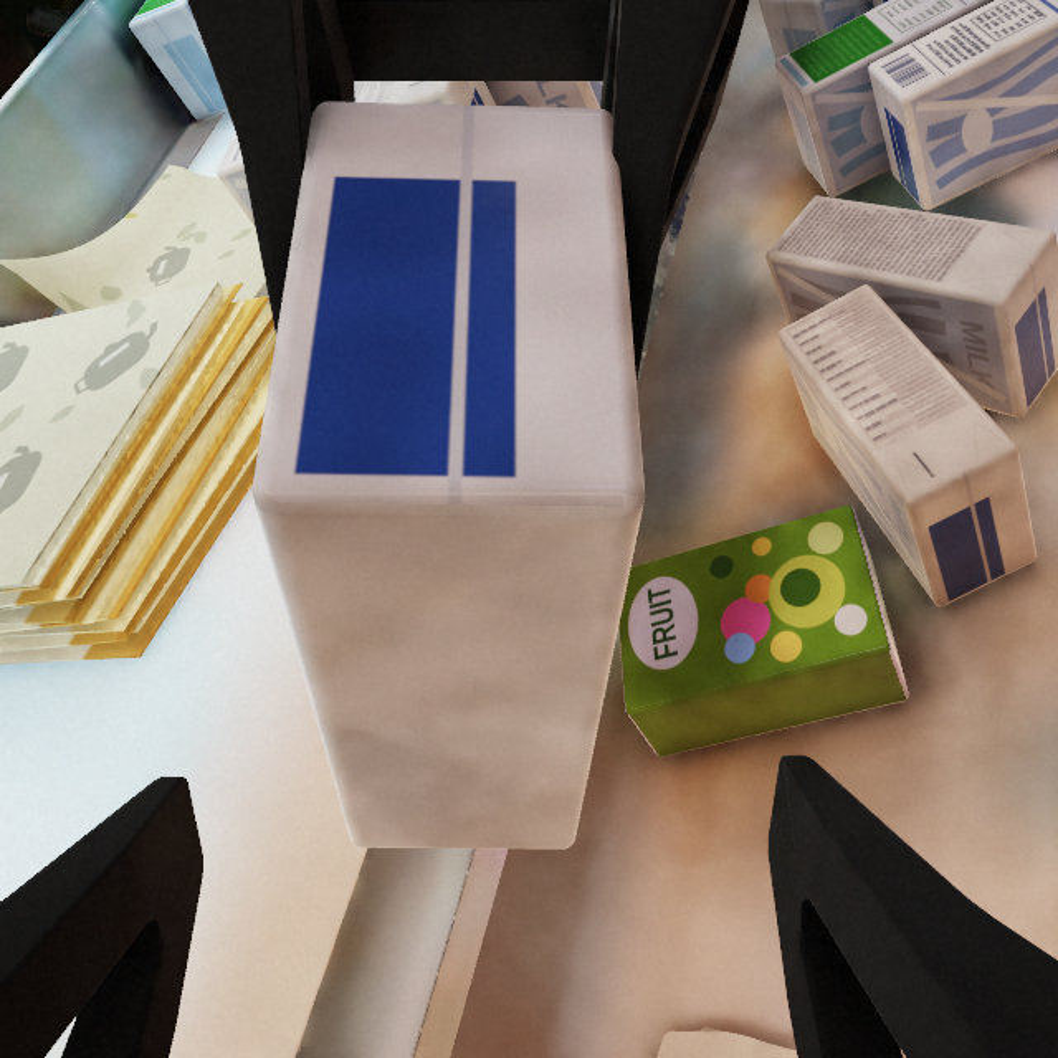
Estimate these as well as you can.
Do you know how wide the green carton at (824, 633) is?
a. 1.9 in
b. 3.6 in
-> b.
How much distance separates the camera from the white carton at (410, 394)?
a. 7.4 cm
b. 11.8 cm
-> b.
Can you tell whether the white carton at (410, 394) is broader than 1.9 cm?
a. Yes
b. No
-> a.
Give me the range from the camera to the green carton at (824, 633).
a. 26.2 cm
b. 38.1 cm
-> b.
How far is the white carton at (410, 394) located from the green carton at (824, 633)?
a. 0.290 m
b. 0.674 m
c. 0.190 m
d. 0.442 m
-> a.
